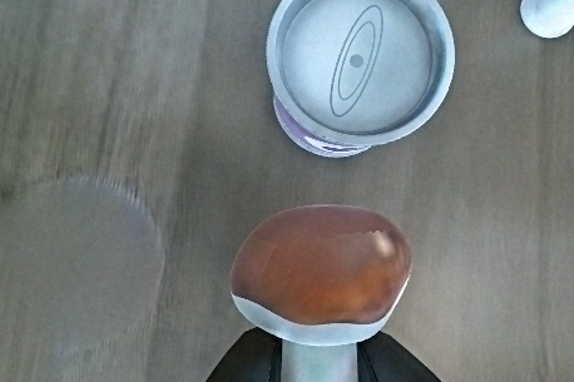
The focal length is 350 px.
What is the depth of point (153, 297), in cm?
16.8
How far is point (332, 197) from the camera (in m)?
0.17
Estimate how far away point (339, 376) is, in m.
0.10
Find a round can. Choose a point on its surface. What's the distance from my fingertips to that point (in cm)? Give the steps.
Where the fingertips would meet: pixel (317, 360), depth ≈ 11.7 cm
Round can: pixel (335, 45), depth ≈ 12.3 cm
Forward = object depth − fingertip depth = 12.3 − 11.7 = 0.6 cm
Right of the fingertips ≈ 0.7 cm
Down from the fingertips ≈ -10.8 cm
Distance = √(forward² + right² + down²) = √(0.6² + 0.7² + (-10.8)²) = 10.8 cm
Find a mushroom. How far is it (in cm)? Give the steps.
Location: (307, 292)
Opposite edges: (230, 284), (373, 335)
Apparent size = √((373 − 230)² + (335 − 284)²) = 152 px
Physical size ≈ 3.8 cm
Distance = focal length × physical size / apparent size = 350 × 3.8 / 152 = 8.8 cm
